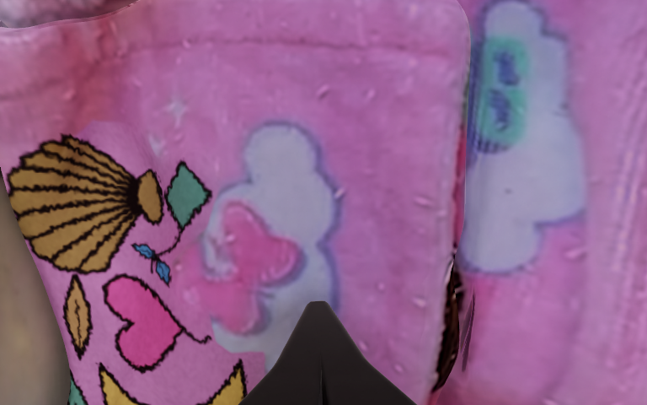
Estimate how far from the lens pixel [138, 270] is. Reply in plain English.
About 15 centimetres from the camera.
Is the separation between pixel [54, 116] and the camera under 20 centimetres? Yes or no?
Yes.
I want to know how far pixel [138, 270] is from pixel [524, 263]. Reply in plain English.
approx 11 centimetres
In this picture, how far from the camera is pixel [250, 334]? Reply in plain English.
Around 13 centimetres.
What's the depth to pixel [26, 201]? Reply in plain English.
About 14 centimetres from the camera.
